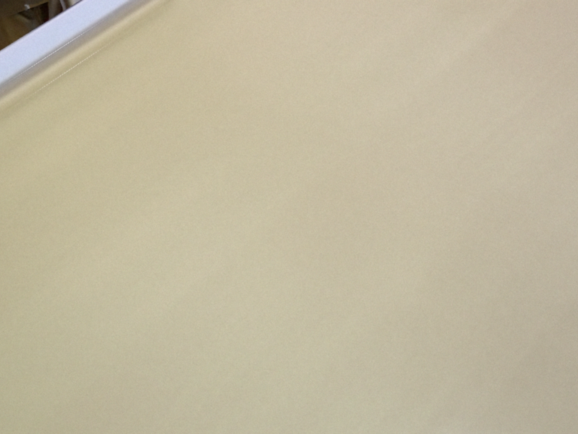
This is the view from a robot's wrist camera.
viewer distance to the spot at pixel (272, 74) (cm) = 28
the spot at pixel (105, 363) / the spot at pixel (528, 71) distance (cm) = 18
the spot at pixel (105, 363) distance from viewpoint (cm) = 23
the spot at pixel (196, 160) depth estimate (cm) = 27
